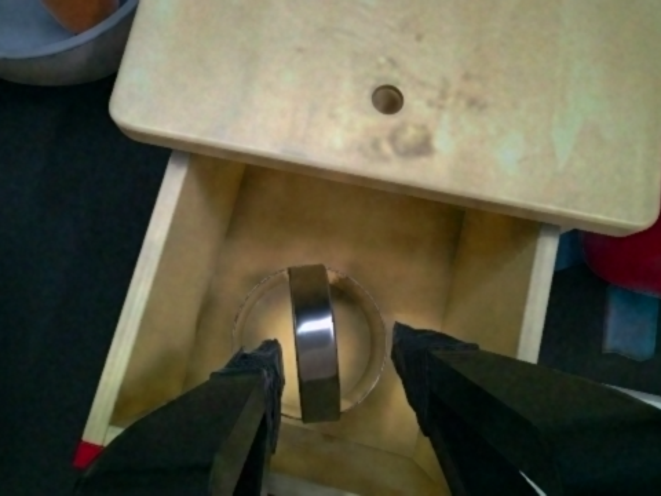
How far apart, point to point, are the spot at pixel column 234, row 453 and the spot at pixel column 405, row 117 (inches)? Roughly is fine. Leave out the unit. 4
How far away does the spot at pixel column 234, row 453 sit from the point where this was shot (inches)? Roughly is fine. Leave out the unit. 3
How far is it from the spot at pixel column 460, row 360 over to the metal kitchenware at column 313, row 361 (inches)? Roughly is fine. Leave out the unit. 2
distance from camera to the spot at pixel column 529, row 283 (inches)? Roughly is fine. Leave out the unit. 6
